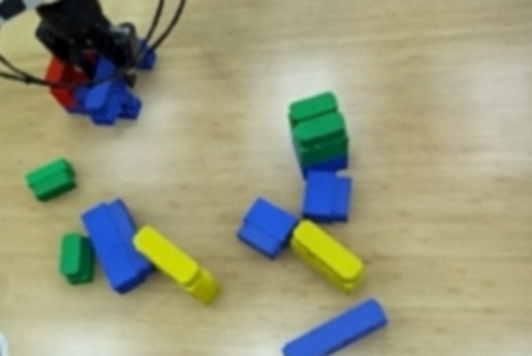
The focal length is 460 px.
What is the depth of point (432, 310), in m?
0.559
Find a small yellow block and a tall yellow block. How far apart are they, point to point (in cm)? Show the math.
Small yellow block: pixel (333, 260), depth ~ 54.1 cm
Tall yellow block: pixel (198, 280), depth ~ 54.0 cm
Gap in the image plane ~ 16.0 cm
Depth gap = 54.1 - 54.0 = 0.1 cm
Straight-line distance = sqrt(gap in the image plane**2 + depth gap**2) = sqrt(16.0**2 + 0.1**2) = 16.0 cm
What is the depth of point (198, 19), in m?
0.802
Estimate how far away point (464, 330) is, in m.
0.545
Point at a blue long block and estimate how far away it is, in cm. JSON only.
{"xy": [343, 325], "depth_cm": 53.0}
